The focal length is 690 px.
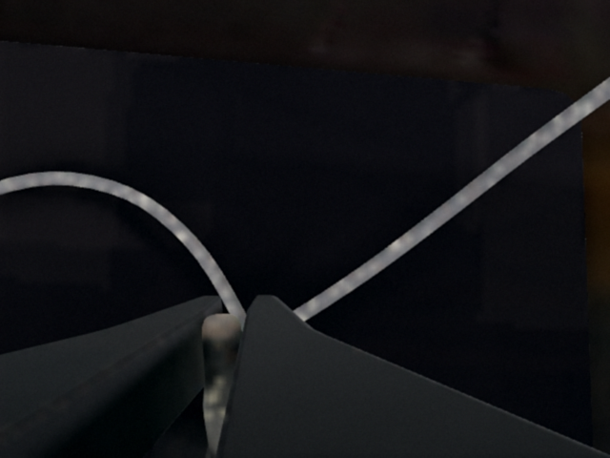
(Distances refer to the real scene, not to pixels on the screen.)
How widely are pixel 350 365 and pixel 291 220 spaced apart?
0.14 m

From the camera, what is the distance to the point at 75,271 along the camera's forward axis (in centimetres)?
18.8

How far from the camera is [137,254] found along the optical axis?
7.48 inches

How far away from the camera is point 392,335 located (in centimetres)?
18.4

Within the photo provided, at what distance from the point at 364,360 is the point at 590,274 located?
0.16m

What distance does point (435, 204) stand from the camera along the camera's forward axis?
196 mm

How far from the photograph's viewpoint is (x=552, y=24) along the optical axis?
218mm

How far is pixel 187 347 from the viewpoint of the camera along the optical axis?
0.07 metres

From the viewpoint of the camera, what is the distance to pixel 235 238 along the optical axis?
7.55 inches

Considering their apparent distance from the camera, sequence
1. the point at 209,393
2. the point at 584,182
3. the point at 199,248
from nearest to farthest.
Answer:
the point at 209,393 < the point at 199,248 < the point at 584,182

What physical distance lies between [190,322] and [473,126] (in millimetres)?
148

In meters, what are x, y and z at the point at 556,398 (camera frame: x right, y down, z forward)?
(0.065, 0.044, 0.180)

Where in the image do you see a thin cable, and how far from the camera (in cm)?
[414, 237], 15.5 cm

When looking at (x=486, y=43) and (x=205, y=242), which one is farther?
(x=486, y=43)

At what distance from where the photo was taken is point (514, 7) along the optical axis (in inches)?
8.63

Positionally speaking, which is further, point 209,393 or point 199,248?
point 199,248

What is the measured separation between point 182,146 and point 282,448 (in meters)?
0.17

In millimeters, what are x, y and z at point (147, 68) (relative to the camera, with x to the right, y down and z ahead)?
(-48, -48, 208)
